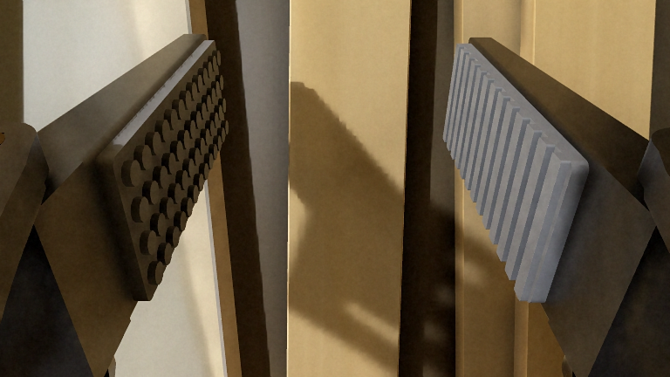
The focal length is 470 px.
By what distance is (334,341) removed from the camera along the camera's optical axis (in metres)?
0.14

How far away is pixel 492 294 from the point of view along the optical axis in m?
0.15

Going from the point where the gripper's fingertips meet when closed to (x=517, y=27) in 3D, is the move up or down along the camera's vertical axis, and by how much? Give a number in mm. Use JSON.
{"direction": "up", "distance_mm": 25}

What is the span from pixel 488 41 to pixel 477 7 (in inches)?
1.91

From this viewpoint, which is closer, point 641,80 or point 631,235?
point 631,235

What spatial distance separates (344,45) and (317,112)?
0.02 m

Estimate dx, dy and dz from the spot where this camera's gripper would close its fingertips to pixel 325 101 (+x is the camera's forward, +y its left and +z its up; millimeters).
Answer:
(26, 3, 2)

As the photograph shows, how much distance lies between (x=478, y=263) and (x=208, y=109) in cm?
9.6

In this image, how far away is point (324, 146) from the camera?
132 mm

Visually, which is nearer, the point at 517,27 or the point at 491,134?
the point at 491,134

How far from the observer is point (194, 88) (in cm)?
8.0

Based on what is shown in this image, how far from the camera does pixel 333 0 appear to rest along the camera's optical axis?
12.7 centimetres

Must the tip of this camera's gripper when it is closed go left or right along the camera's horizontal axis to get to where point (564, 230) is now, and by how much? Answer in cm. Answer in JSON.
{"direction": "right", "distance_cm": 2.7}

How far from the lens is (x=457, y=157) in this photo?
3.78 inches

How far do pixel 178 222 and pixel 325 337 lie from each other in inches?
3.10

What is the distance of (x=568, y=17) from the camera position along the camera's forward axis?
12.8 cm

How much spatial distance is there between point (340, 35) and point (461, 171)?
0.187 feet

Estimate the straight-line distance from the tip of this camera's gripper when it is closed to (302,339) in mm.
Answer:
75

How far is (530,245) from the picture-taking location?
6.1 cm

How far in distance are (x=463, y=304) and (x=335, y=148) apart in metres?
0.06

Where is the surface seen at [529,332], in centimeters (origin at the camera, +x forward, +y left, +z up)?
(13.8, -5.7, -4.2)

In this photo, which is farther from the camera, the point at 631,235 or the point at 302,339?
the point at 302,339

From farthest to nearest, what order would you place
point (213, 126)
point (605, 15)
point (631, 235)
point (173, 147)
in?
point (605, 15) → point (213, 126) → point (173, 147) → point (631, 235)

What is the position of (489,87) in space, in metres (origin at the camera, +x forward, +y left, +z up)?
(0.079, -0.026, 0.017)

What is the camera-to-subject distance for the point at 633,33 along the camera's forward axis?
0.13 meters

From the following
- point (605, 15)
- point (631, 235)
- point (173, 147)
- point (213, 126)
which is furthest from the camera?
point (605, 15)

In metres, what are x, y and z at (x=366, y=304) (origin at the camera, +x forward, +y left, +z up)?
(0.137, -0.009, -0.034)
